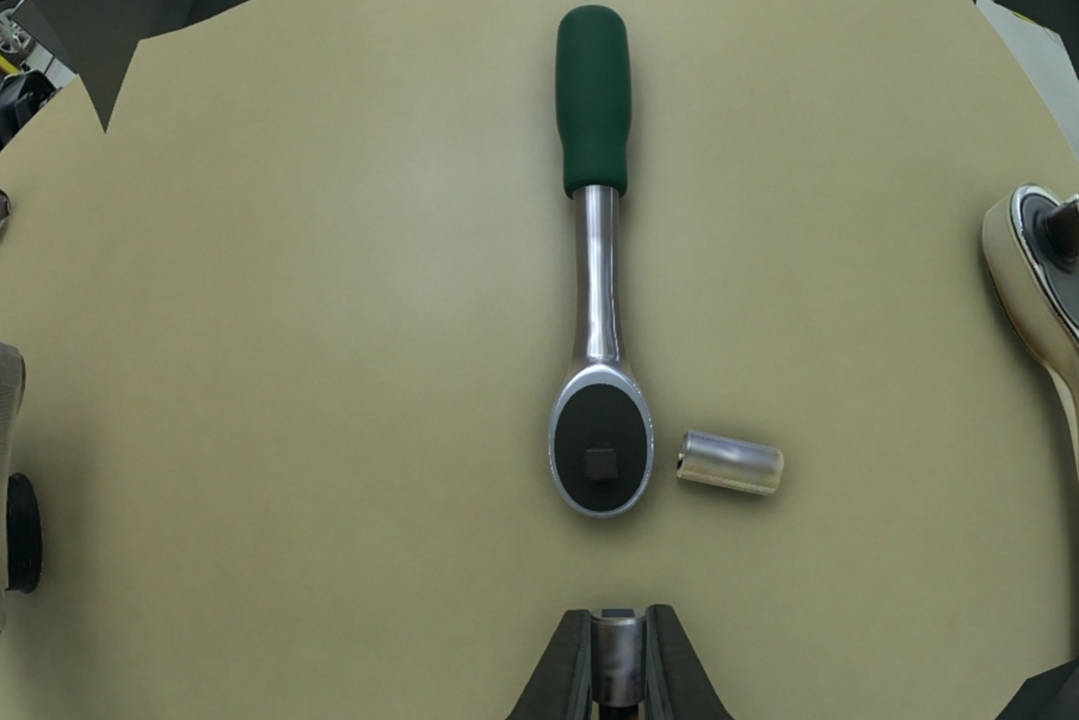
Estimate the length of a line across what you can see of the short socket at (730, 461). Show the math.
Physical span ≈ 1.1 cm
Edge pixels: (725, 487), (736, 439)
Span in the image = sqrt((736 - 725)^2 + (487 - 439)^2) = 49 px
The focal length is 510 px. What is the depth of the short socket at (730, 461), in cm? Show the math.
Distance = focal length * physical span / span in the image = 510 * 1.1 / 49 = 11.4 cm
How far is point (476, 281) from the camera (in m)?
0.133
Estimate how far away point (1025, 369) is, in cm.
12.7
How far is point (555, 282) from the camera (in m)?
0.133
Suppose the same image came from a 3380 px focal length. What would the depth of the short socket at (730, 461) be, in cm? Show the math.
Distance = focal length * physical span / span in the image = 3380 * 1.1 / 49 = 75.9 cm
